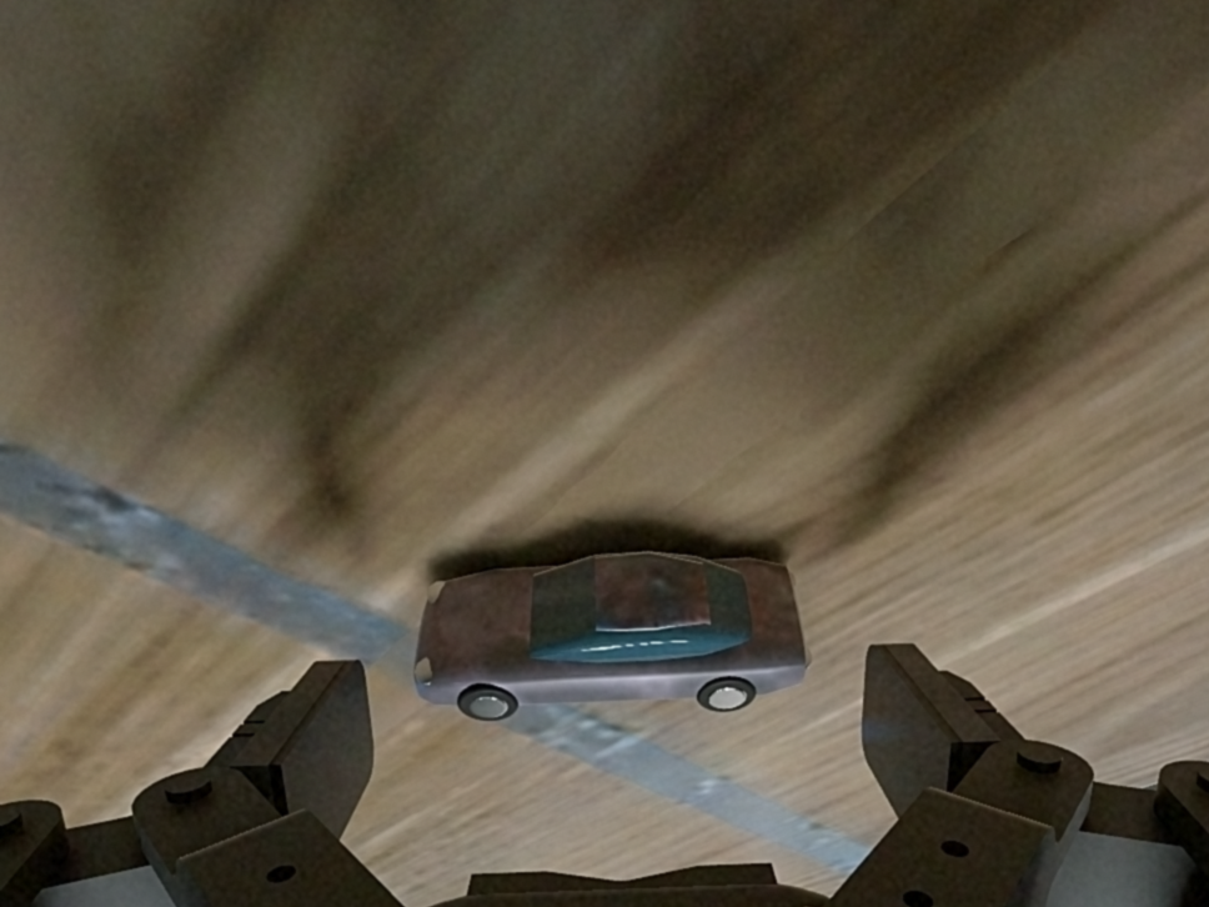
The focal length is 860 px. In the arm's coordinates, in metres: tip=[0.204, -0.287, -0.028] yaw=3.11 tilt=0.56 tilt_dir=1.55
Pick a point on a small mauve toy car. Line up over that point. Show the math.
Small mauve toy car: at (526, 617)
Where the gripper would land: (614, 572)
Offset right in the picture ≈ -0.016 m
Offset up in the picture ≈ 0.005 m (measured parallel to the ground, though from here the point appears below the landing spot)
Picture right, in the arm's axes = (cos(yaw), sin(yaw)) = (cos(3.11), sin(3.11)) = (-1.000, 0.032)
Picture up, in the arm's axes = (-sin(yaw), cos(yaw)) = (-0.032, -1.000)
Move = offset right * picture right + offset up * picture up = -0.016 * (-1.000, 0.032) + 0.005 * (-0.032, -1.000) = (0.016, -0.006) m
Goal = tip + move = (0.204, -0.287) + (0.016, -0.006) = (0.220, -0.293) m
Distance to move = sqrt(0.016^2 + (-0.006)^2) = 0.017 m
Lined up already (within 0.02 m)? 0.017 < 0.02, so yes
